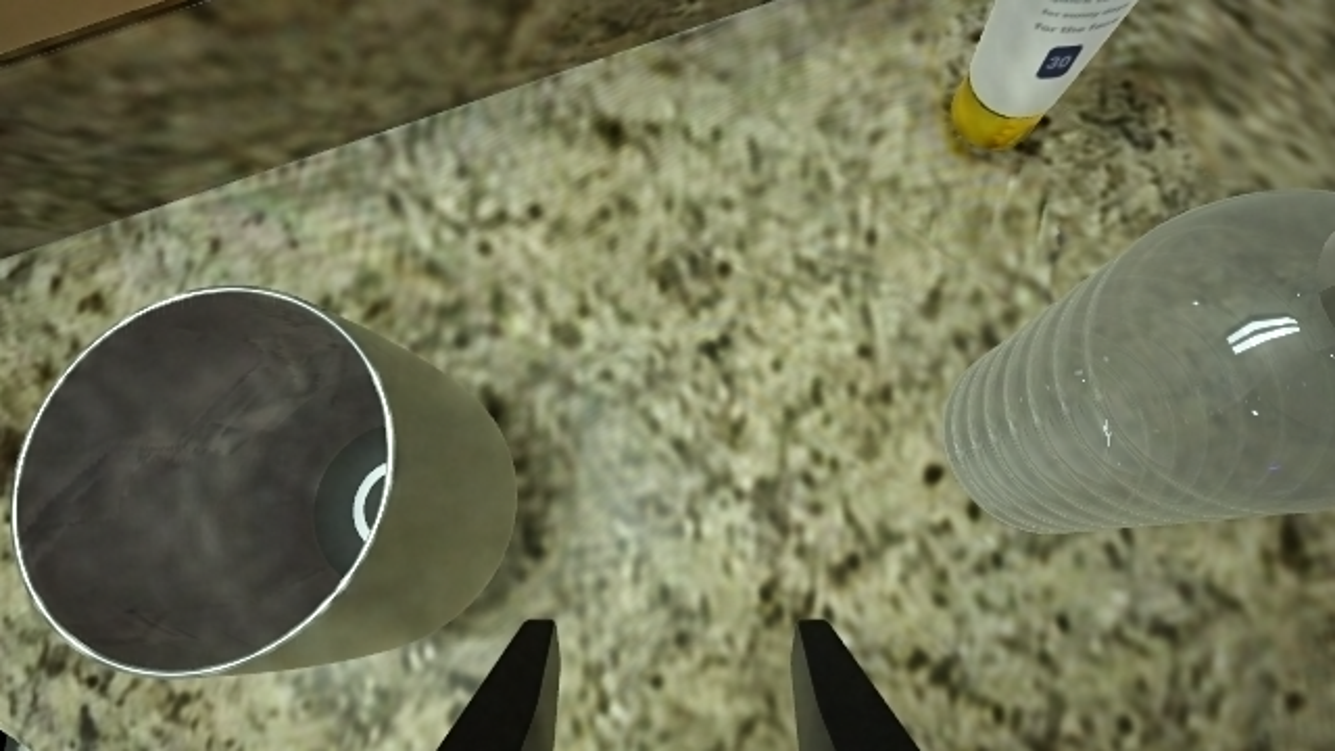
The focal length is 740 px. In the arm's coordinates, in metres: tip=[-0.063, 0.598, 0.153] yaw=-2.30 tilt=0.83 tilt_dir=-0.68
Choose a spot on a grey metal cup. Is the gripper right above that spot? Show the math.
Grey metal cup: pixel (349, 453)
Spot straight below the gripper: (693, 596)
Offset right in the picture: about -0.115 m
Offset up in the picture: about 0.046 m
Picture right, in the arm's axes = (cos(yaw), sin(yaw)) = (cos(-2.30), sin(-2.30)) = (-0.666, -0.746)
Picture up, in the arm's axes = (-sin(yaw), cos(yaw)) = (0.746, -0.666)
Move = offset right * picture right + offset up * picture up = -0.115 * (-0.666, -0.746) + 0.046 * (0.746, -0.666) = (0.111, 0.055) m
Target = tip + move = (-0.063, 0.598) + (0.111, 0.055) = (0.048, 0.653) m
Length of the move = sqrt(0.111^2 + 0.055^2) = 0.124 m
Lined up (within 0.02 m)? 0.124 >= 0.02, so no
